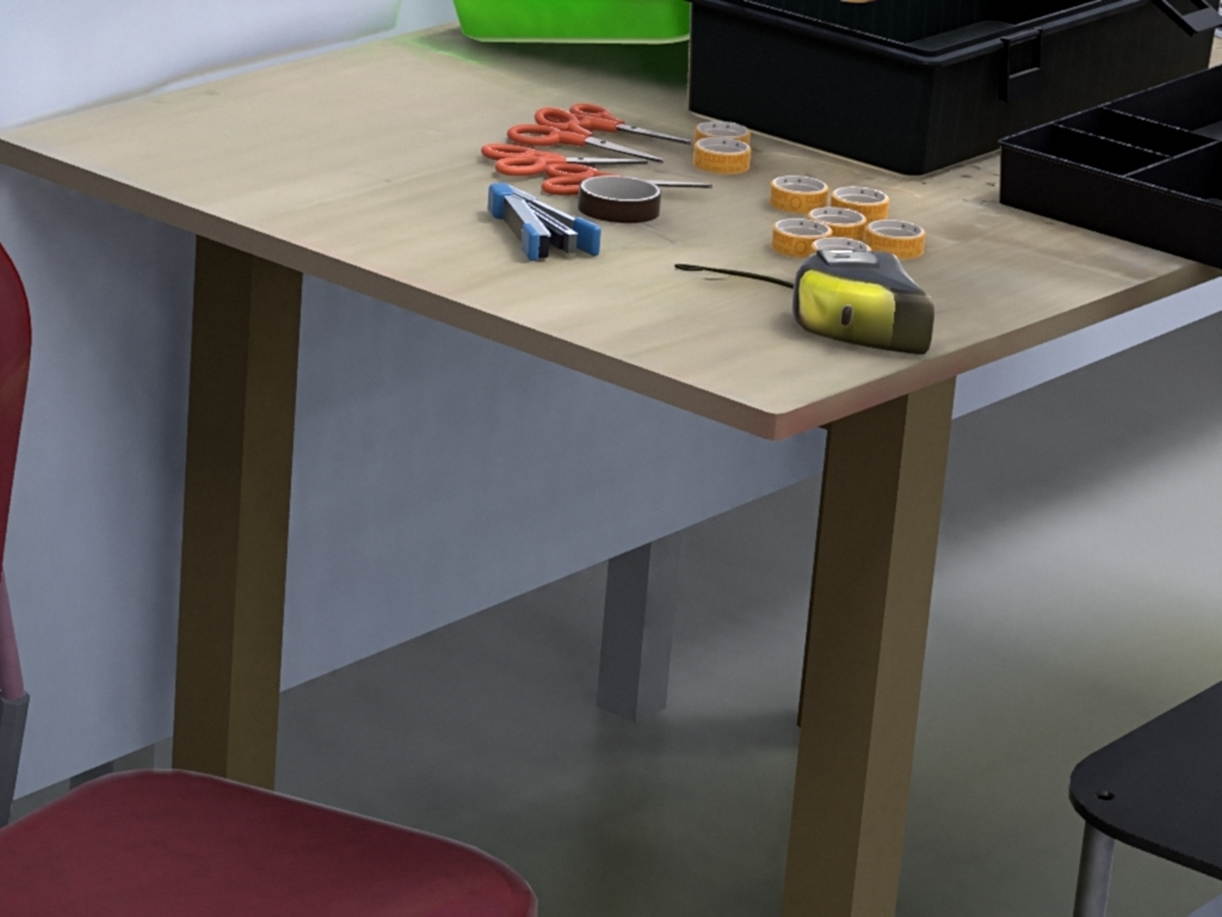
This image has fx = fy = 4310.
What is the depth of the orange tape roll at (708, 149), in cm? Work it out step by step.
Physical size ≈ 3.5 cm
Opposite edges: (693, 155), (750, 155)
Apparent size = 750 − 693 = 57 px
Depth = focal length × physical size ÷ apparent size = 4310 × 3.5 ÷ 57 = 264.6 cm
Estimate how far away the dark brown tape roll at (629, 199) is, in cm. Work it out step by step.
Physical size ≈ 4.8 cm
Opposite edges: (578, 196), (660, 203)
Apparent size = √((660 − 578)² + (203 − 196)²) = 82 px
Depth = focal length × physical size ÷ apparent size = 4310 × 4.8 ÷ 82 = 252.3 cm
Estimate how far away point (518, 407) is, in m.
3.075
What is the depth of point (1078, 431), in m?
4.128
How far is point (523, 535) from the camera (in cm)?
312.5
